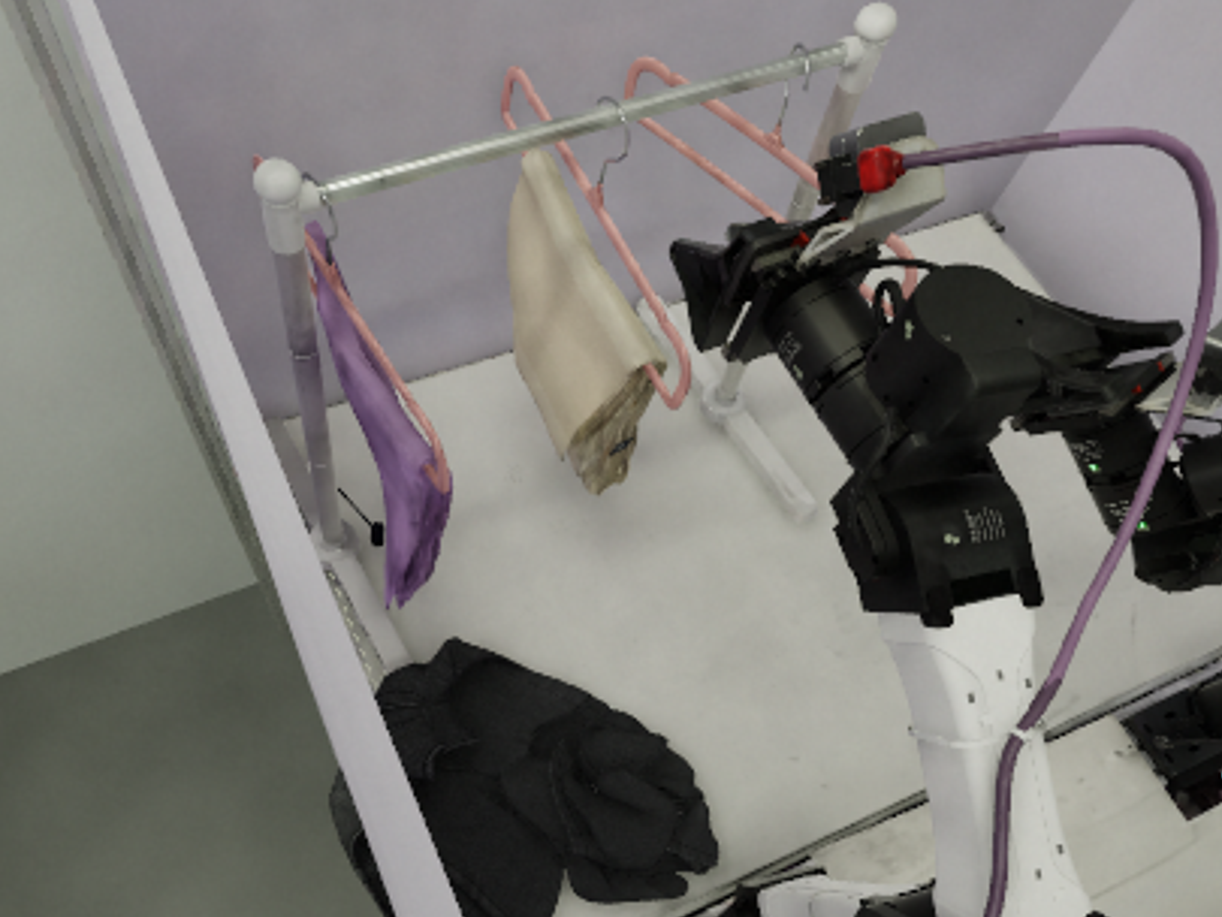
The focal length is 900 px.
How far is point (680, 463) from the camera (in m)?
1.148
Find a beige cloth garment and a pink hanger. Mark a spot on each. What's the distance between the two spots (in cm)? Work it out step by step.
Beige cloth garment: pixel (550, 257), depth ≈ 81.2 cm
Pink hanger: pixel (592, 197), depth ≈ 73.3 cm
Offset in the image plane ≈ 3.9 cm
Depth offset = 81.2 - 73.3 = 7.9 cm
Straight-line distance = √(offset in the image plane² + depth offset²) = √(3.9² + 7.9²) = 8.8 cm
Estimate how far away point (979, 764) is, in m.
0.452
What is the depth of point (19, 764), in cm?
165.8
